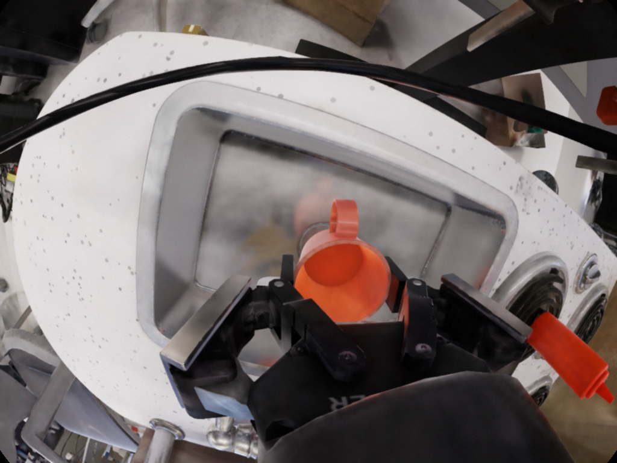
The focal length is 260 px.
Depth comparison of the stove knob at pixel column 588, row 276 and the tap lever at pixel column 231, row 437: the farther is the stove knob.
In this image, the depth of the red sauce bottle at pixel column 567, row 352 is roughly 11.5 cm.
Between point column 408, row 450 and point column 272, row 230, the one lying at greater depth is point column 272, row 230.
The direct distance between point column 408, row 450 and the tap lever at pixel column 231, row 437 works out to 17.7 cm.
